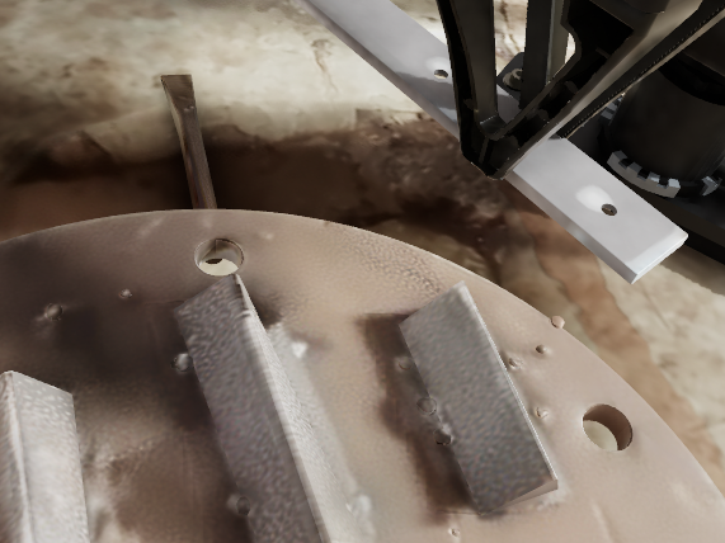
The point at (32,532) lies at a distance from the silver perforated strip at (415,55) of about 16.3 cm.
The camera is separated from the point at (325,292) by 27.6 cm.
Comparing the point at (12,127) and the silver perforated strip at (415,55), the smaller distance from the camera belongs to the silver perforated strip at (415,55).
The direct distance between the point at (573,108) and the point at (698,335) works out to 26.9 cm.
